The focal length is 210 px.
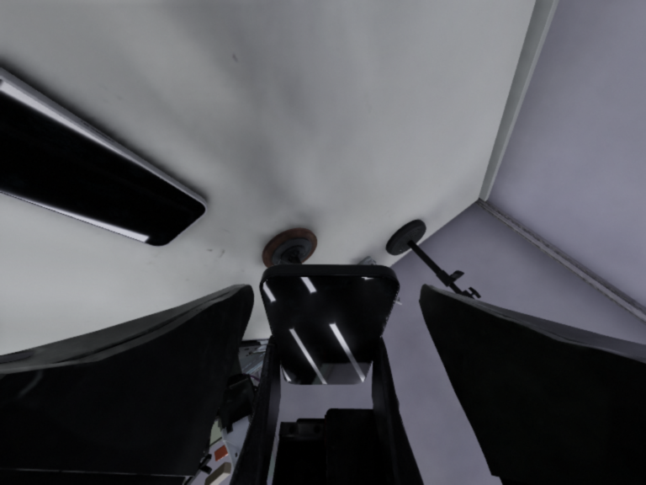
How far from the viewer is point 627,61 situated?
22.5 cm

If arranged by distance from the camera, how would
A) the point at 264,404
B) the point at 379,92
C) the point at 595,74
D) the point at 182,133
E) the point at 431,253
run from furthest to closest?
the point at 431,253 > the point at 595,74 > the point at 379,92 > the point at 182,133 > the point at 264,404

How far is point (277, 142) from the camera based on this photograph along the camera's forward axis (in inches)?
8.41

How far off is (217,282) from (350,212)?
0.791 feet

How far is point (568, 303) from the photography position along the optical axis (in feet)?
1.580

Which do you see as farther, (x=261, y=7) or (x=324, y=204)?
(x=324, y=204)

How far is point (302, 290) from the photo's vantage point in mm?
106

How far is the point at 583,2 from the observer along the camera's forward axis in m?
0.222

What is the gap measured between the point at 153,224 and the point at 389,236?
0.437m

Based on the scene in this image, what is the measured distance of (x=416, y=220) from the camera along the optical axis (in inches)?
19.72

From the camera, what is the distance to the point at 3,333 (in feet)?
0.722

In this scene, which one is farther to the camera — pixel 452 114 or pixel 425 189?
pixel 425 189

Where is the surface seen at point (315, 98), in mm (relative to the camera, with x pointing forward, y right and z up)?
(200, -7, 138)

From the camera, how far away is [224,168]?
0.207 metres

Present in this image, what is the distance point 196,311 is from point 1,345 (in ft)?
1.189

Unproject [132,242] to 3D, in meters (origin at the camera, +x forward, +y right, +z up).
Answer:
(0.216, -0.197, 0.000)

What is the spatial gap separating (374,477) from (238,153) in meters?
0.275
